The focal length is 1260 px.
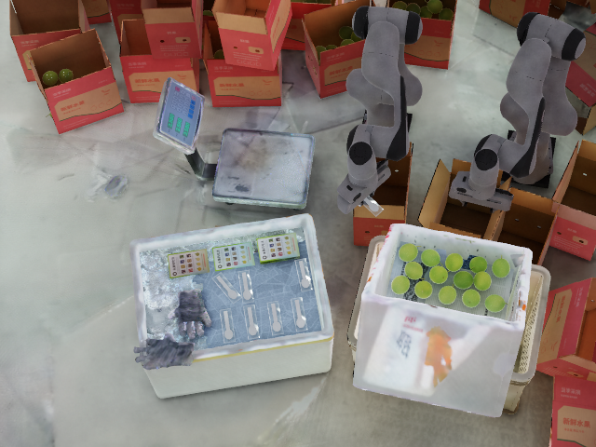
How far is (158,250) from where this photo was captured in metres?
4.07

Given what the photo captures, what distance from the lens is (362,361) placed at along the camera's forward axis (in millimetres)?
3490

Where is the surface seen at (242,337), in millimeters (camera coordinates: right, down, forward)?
(-171, 352, 3900)

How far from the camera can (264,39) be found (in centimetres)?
425.6

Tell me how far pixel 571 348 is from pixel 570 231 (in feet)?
1.74

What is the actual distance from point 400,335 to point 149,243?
39.45 inches

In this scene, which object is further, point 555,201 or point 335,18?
point 335,18

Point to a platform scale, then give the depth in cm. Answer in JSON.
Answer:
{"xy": [249, 164], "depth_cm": 442.6}

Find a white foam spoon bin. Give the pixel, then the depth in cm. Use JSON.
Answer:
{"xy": [225, 370], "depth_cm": 396.3}

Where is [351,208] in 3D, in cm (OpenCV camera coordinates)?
(16.6, -4.8, 392.6)

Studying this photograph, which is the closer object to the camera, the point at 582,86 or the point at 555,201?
the point at 555,201

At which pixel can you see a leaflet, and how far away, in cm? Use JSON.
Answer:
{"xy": [186, 264], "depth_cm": 403.3}

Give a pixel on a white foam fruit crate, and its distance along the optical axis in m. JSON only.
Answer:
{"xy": [390, 364], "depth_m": 3.475}

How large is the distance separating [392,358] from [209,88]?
1.51 m

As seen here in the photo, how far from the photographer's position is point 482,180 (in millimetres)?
3900

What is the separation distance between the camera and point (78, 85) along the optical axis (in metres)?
4.44

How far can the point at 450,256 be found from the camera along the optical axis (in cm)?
387.8

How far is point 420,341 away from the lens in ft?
11.24

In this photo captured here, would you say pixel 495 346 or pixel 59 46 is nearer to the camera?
pixel 495 346

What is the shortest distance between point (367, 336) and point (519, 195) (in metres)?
0.96

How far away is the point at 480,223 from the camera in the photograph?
4.38 meters
